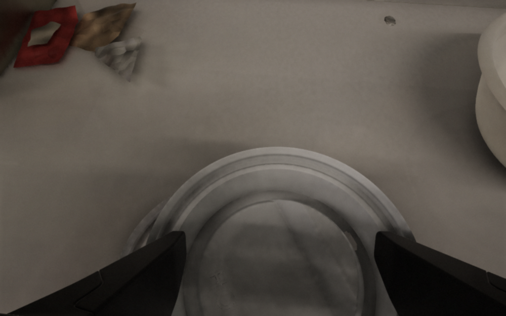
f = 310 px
How big a vertical shift, in the tool frame, aims the gripper at the brown packet @ 109,26? Tell me briefly. Answer: Roughly 0.099 meters up.
What distance lies between the red packet @ 34,50 and the tips of the gripper? Tell me briefly. Answer: About 0.263 meters straight-line.
Compared with the jaws, is the brown packet @ 109,26 on the left or the right? Answer in a sentence. Answer: That's left.
